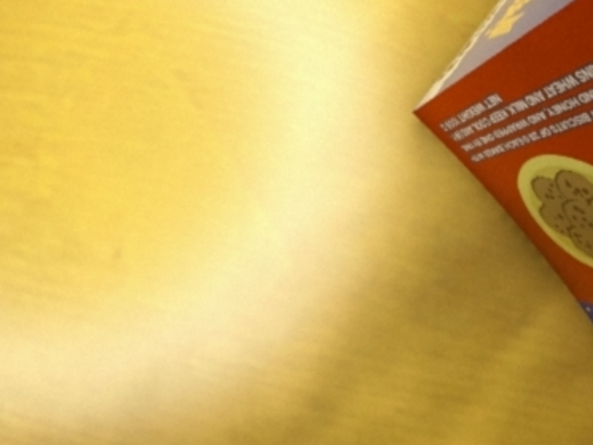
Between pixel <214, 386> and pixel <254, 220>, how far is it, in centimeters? 7 cm
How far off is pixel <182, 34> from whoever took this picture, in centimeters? I'd estimate 22 cm.
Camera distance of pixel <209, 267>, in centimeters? Depth: 22 cm.
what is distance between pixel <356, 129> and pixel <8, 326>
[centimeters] It comes to 18 cm.
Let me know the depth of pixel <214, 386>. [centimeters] Roughly 21 cm.
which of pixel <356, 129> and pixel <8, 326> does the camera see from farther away I'd go with pixel <356, 129>.
